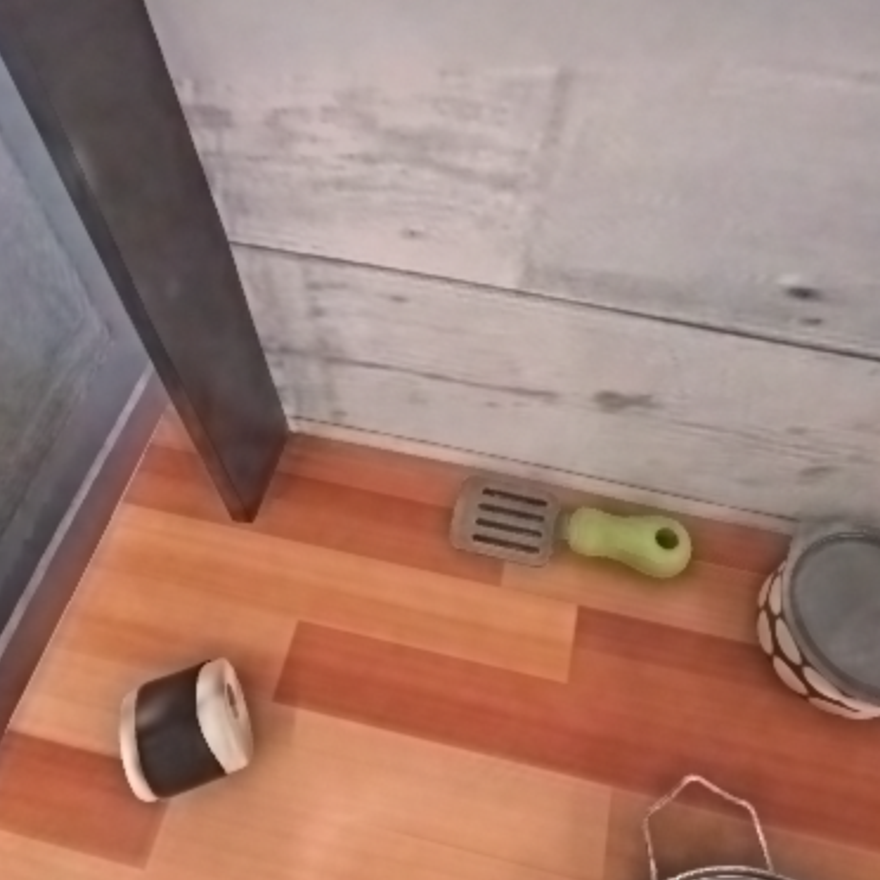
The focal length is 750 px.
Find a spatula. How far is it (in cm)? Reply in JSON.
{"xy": [637, 547], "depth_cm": 28.5}
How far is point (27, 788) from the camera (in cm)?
25.8
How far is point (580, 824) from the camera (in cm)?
25.3
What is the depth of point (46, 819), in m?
0.253
